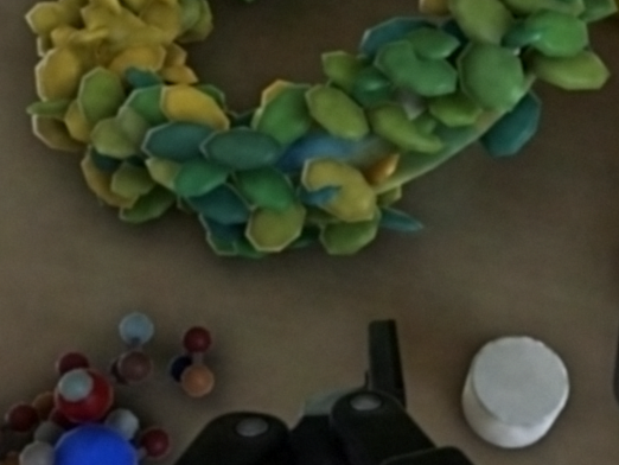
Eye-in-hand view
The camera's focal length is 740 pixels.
Prompt: Depth to the molecule model at pixel column 66, row 447, please. Answer in metres. Answer in a sentence.
Response: The camera is 0.184 m from the molecule model at pixel column 66, row 447.

Prompt: depth from camera for the small white bottle cap at pixel column 502, row 396
Answer in metres. Tell me briefly.
Response: Somewhere near 0.186 m.

Prompt: The spot at column 352, row 101 vs the spot at column 4, row 176: is the first one nearer the camera? True or false?
Response: True

